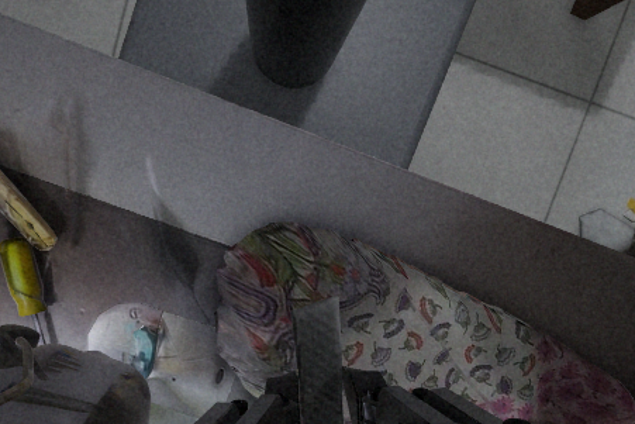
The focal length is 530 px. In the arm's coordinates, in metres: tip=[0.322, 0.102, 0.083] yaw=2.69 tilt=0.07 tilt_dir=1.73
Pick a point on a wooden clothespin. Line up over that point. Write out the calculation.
Wooden clothespin: at (9, 207)
Going straight down, the gripper lands at: (305, 320)
Gap right in the image ≈ -0.174 m
Gap up in the image ≈ 0.078 m
Image right, in the arm's axes = (cos(yaw), sin(yaw)) = (cos(2.69), sin(2.69)) = (-0.900, 0.436)
Image up, in the arm's axes = (-sin(yaw), cos(yaw)) = (-0.436, -0.900)
Move = gap right × image right + gap up × image up = -0.174 × (-0.900, 0.436) + 0.078 × (-0.436, -0.900) = (0.123, -0.146) m
Goal = tip + move = (0.322, 0.102) + (0.123, -0.146) = (0.445, -0.044) m
Length of the move = √(0.123² + (-0.146)²) = 0.191 m
Lined up before moving (within 0.02 m)? 0.191 ≥ 0.02, so no
